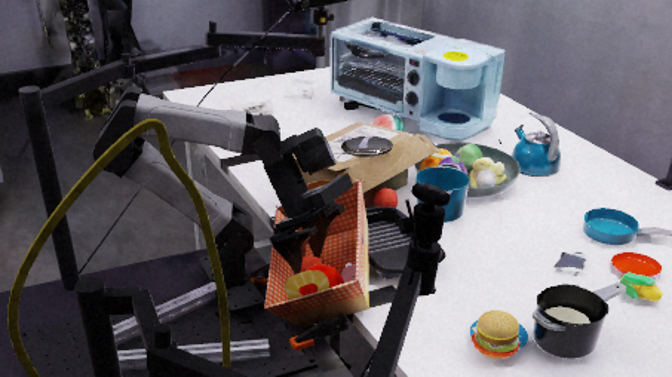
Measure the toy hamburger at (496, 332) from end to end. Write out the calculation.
Actual span ~ 7.9 cm
Opposite edges: (496, 310), (496, 358)
Span in the image = 358 - 310 = 48 px
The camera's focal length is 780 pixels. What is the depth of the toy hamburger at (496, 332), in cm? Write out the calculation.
Distance from the camera = focal length * actual span / span in the image = 780 * 7.9 / 48 = 128.4 cm
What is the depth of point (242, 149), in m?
1.323
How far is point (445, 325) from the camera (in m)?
1.373
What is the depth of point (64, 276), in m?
1.503
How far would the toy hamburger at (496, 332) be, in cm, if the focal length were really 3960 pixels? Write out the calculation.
Distance from the camera = focal length * actual span / span in the image = 3960 * 7.9 / 48 = 651.8 cm
